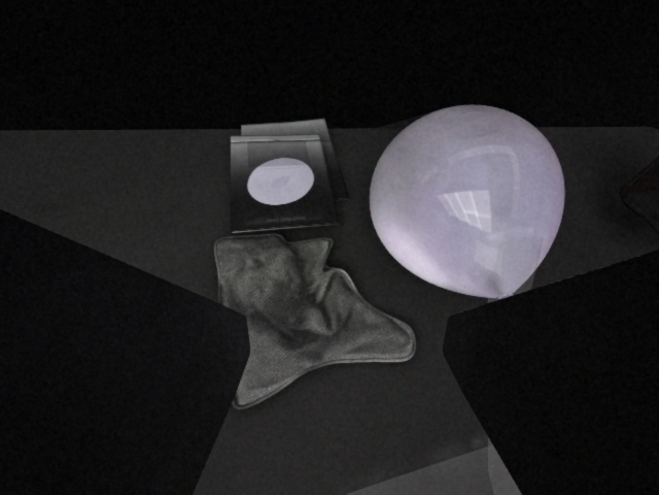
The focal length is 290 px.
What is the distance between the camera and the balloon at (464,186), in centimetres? 21.5 centimetres
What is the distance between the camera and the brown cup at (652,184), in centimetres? 34.4 centimetres
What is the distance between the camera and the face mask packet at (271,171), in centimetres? 37.9 centimetres
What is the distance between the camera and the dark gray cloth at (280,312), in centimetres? 28.4 centimetres
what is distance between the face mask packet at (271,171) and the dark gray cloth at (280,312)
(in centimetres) 19.0 centimetres
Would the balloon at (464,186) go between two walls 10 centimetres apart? No
